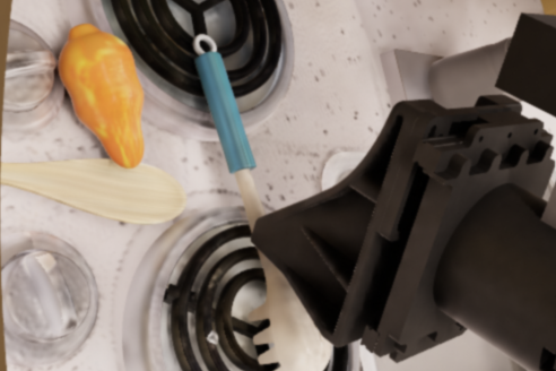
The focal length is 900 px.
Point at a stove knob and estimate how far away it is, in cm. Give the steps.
Location: (40, 317)
Endpoints: (45, 251), (45, 343)
Span in pixels = 343 - 251 = 92 px
True span ≈ 3.5 cm
Depth = focal length × true span / span in pixels = 900 × 3.5 / 92 = 34.2 cm
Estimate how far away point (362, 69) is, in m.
0.567
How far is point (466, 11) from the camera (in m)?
0.688
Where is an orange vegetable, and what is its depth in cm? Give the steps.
Location: (88, 50)
Endpoints: (79, 25), (137, 165)
Span in pixels = √((137 - 79)² + (165 - 25)²) = 152 px
True span ≈ 6.5 cm
Depth = focal length × true span / span in pixels = 900 × 6.5 / 152 = 38.5 cm
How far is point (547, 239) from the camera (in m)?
0.316
